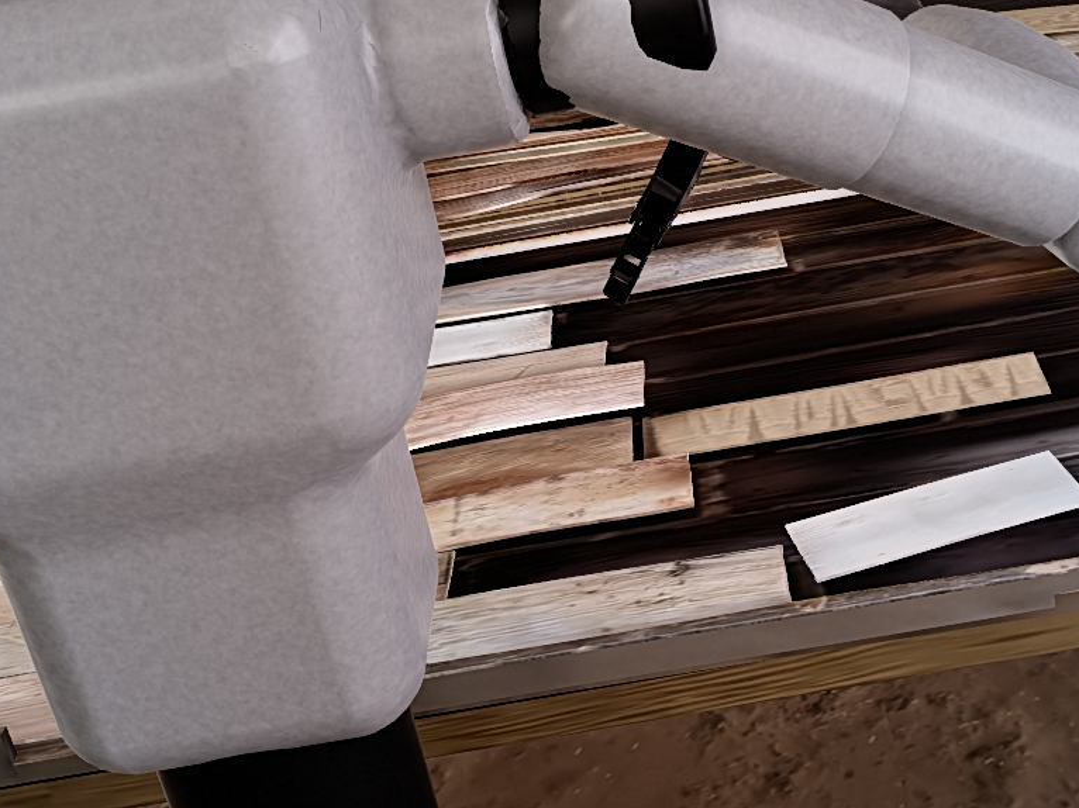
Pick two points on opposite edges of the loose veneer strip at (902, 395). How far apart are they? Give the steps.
Real span ~ 29.4 cm
Endpoints: (644, 440), (1042, 372)
Span in pixels = sqrt((1042 - 644)**2 + (440 - 372)**2) = 404 px
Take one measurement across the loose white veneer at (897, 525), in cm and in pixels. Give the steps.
Real span ~ 18.8 cm
Endpoints: (800, 554), (1071, 475)
Span in pixels = sqrt((1071 - 800)**2 + (554 - 475)**2) = 282 px
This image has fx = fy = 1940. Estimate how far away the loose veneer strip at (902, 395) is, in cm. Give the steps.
Distance = focal length * real span / span in pixels = 1940 * 29.4 / 404 = 141.2 cm
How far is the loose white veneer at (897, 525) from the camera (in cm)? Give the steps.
Distance = focal length * real span / span in pixels = 1940 * 18.8 / 282 = 129.3 cm
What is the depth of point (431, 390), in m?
1.529
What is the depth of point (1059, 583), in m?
1.160
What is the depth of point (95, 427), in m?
0.810
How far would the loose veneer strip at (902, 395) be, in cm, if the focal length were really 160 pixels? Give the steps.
Distance = focal length * real span / span in pixels = 160 * 29.4 / 404 = 11.6 cm
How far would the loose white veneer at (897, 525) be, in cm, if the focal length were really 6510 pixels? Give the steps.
Distance = focal length * real span / span in pixels = 6510 * 18.8 / 282 = 434.0 cm
